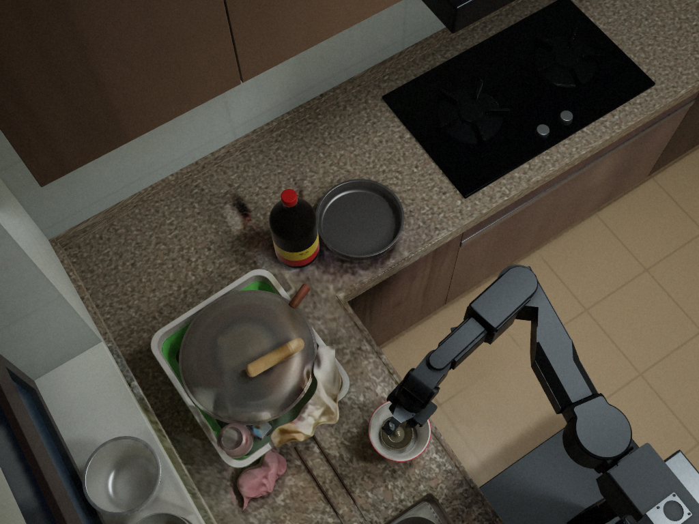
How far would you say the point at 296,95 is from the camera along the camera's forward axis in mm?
2371

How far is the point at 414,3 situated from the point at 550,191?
733 mm

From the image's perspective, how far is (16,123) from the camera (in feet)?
4.45

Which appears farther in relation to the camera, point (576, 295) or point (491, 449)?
point (576, 295)

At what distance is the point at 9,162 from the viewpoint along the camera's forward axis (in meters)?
1.91

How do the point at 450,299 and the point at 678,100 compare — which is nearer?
the point at 678,100

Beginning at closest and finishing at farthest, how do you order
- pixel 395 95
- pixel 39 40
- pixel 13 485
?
pixel 39 40 < pixel 13 485 < pixel 395 95

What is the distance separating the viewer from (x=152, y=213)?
2316mm

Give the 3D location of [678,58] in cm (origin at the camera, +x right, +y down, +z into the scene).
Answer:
(103.5, -64.2, 253.0)

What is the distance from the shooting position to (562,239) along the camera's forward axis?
3.15 m

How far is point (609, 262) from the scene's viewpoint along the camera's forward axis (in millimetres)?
3101

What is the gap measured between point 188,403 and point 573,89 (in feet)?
4.86

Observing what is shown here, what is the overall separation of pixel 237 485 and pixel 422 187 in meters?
0.98

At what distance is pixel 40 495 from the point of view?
149.5 cm

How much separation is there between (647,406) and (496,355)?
555mm

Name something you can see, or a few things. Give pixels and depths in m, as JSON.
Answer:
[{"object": "steel basin", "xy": [133, 483], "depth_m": 1.895}, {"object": "steel wok cover", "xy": [264, 355], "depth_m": 1.948}, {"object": "beige cloth", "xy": [303, 428], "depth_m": 1.908}, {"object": "pink towel", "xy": [272, 466], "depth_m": 1.966}, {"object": "dark grey pan", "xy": [372, 213], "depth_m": 2.303}, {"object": "soy sauce bottle", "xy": [298, 220], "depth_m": 2.041}]

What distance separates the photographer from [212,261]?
88.50 inches

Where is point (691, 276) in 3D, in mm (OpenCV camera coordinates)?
(1306, 56, 3071)
